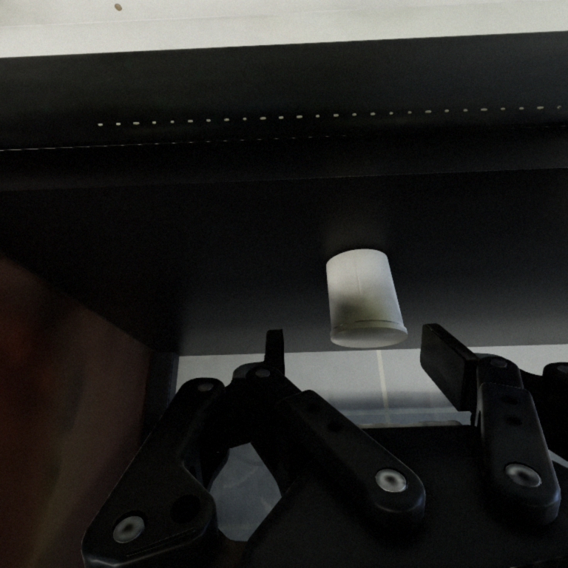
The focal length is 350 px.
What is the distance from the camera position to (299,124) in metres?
0.120

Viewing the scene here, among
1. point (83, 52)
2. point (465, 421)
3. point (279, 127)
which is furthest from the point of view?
point (83, 52)

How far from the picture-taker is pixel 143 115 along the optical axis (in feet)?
0.408

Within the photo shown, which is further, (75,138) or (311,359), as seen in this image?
(311,359)

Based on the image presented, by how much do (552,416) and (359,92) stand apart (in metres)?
0.126

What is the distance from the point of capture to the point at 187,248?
192 millimetres

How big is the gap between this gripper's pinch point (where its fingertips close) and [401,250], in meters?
0.066

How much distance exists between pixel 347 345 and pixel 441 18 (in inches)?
29.07

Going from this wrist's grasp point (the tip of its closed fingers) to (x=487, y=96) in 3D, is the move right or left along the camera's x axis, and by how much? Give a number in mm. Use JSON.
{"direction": "right", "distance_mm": 40}

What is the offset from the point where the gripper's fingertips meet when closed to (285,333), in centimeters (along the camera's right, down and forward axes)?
(-3.1, 2.2, 17.8)

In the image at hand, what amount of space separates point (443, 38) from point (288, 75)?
65 millimetres

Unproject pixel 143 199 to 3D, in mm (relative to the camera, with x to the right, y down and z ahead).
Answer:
(-61, -37, 153)

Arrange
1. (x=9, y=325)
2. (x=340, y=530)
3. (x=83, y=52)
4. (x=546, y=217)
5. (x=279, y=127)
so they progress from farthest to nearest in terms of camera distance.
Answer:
(x=83, y=52), (x=9, y=325), (x=546, y=217), (x=279, y=127), (x=340, y=530)

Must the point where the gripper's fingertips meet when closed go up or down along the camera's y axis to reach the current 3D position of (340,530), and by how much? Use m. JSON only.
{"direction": "down", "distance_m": 0.018}

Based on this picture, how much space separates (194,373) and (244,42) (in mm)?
593

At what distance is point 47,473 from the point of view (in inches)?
9.09

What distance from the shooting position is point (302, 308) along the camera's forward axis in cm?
28.1

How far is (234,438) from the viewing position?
0.111 meters

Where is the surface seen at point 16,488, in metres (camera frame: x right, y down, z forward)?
(-0.157, 0.120, 0.205)

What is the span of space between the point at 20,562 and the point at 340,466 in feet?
0.818

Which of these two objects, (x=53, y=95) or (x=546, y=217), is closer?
(x=53, y=95)

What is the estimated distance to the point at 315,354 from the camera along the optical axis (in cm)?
42.1

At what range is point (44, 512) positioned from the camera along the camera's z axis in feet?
0.743

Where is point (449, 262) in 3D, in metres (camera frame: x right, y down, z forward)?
(0.102, -0.013, 0.215)

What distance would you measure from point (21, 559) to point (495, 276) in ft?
1.127

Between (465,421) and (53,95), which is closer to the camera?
(53,95)

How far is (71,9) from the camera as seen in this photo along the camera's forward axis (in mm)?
657
